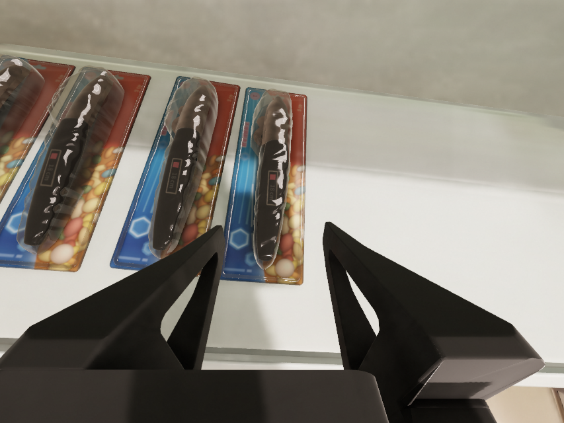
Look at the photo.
Has the surface at (x=17, y=141) got more than 40 cm of space between it and the camera? (Y/N)
N.
Estimate, in the real 3D scene, the distance from the surface at (x=425, y=76) to the surface at (x=199, y=257). [centimetres]
32.1 cm.
Camera-to-surface at (x=430, y=0) range (centimetres)?
19.2 cm.
Now determine: the surface at (x=459, y=52) or the surface at (x=337, y=325), which is farther from the camera?
The surface at (x=459, y=52).
Check which of the surface at (x=305, y=162) and the surface at (x=199, y=257) is farther from the camera.
The surface at (x=305, y=162).
What is the distance between the surface at (x=17, y=141) and the surface at (x=430, y=0), measured point to point (centimetres)?
40.3 cm.
